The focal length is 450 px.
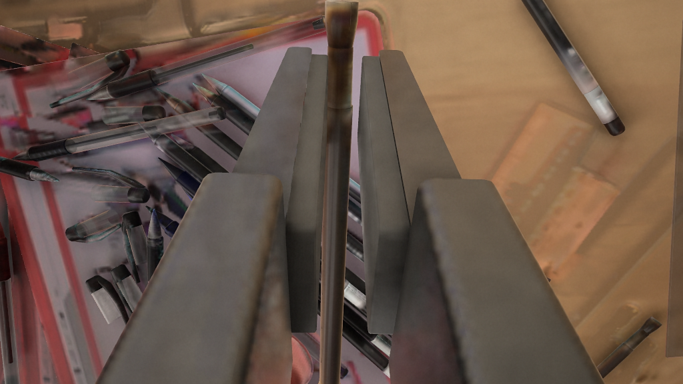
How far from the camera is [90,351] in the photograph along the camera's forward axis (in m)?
0.272

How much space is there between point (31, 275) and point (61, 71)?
4.81 inches

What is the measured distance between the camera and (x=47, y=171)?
0.830 feet

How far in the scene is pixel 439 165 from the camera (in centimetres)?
5.2

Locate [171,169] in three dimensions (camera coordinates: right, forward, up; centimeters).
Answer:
(-8.7, 23.0, 1.1)

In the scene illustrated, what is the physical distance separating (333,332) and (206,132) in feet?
0.488

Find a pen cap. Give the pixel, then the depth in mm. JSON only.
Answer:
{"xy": [135, 235], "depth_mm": 242}

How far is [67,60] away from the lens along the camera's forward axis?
239 mm

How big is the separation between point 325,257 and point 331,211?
0.040ft

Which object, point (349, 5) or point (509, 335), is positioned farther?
point (349, 5)

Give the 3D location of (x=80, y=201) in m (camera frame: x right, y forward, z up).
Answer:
(-0.148, 0.254, -0.005)

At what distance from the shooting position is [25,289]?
0.889 ft

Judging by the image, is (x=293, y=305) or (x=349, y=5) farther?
(x=349, y=5)

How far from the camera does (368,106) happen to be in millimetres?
65

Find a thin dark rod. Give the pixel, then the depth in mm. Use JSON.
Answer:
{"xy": [617, 359], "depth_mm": 230}

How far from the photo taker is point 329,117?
0.287ft

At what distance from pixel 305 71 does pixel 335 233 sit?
0.039 metres

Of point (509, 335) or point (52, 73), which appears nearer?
point (509, 335)

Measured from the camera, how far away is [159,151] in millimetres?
243
